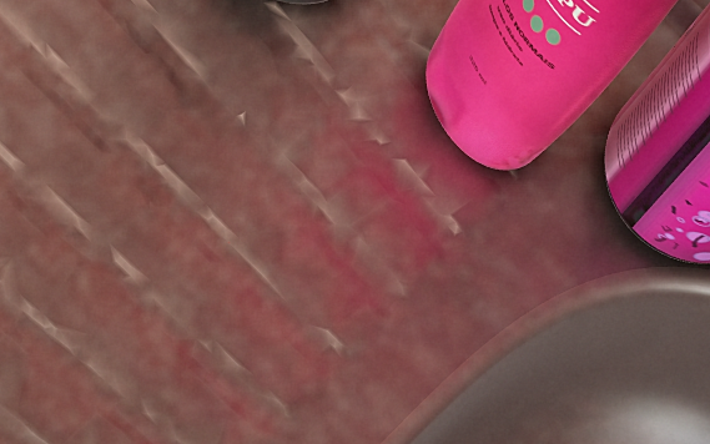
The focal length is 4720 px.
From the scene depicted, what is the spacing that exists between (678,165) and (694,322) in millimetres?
105

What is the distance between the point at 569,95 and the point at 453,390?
122mm

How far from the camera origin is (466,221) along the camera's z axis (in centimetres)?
169.4

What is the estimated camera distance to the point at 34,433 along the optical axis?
1627 millimetres

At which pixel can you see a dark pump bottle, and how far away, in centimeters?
(671, 149), 164.4 centimeters

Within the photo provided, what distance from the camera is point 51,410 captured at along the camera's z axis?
5.350ft

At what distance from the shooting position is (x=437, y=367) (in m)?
1.675

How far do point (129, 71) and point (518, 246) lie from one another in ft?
0.504

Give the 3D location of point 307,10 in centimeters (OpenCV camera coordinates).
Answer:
(-1.7, -7.7, 170.6)

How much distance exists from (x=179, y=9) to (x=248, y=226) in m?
0.085

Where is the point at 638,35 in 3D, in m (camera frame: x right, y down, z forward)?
(0.094, -0.062, 1.573)

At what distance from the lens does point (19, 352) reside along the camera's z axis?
1635 millimetres

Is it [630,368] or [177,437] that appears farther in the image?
[630,368]

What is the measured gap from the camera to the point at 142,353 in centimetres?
164.6

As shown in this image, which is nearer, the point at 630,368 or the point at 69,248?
the point at 69,248

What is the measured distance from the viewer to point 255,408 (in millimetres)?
1651

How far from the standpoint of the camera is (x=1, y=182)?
1.655 m
